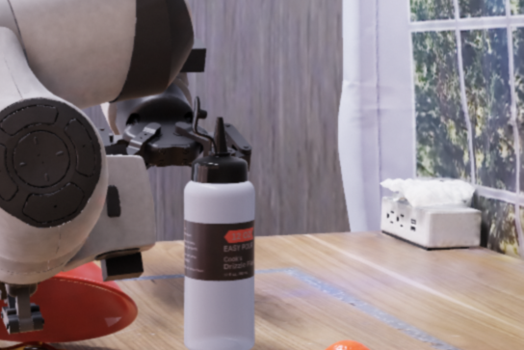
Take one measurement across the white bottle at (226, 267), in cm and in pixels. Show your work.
Actual size ~ 5.9 cm
Edges: (184, 267), (254, 267)
Size in the image = 254 - 184 = 70 px
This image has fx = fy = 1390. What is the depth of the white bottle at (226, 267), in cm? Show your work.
Depth = focal length * actual size / size in the image = 1390 * 5.9 / 70 = 117.2 cm
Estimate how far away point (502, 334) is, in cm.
124.7
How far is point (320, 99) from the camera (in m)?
3.060
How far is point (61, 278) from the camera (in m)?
1.065
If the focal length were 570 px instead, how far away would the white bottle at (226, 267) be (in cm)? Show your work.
Depth = focal length * actual size / size in the image = 570 * 5.9 / 70 = 48.0 cm
